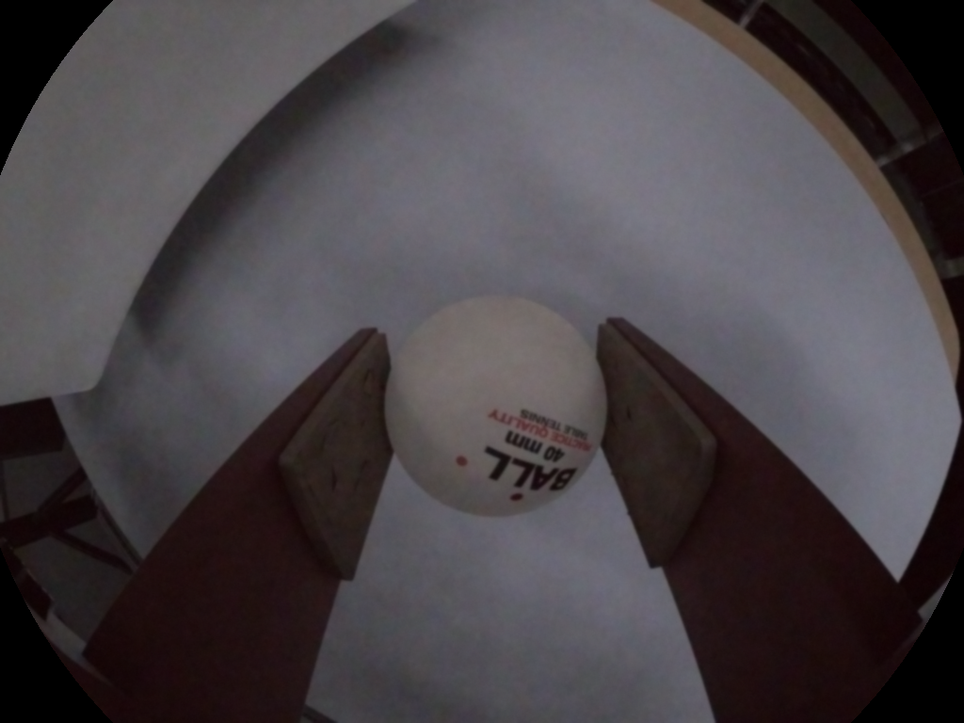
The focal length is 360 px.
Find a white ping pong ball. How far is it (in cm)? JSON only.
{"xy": [480, 409], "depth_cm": 4.5}
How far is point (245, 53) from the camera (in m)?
0.061
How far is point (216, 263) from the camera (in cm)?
13.2
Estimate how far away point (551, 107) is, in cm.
12.8
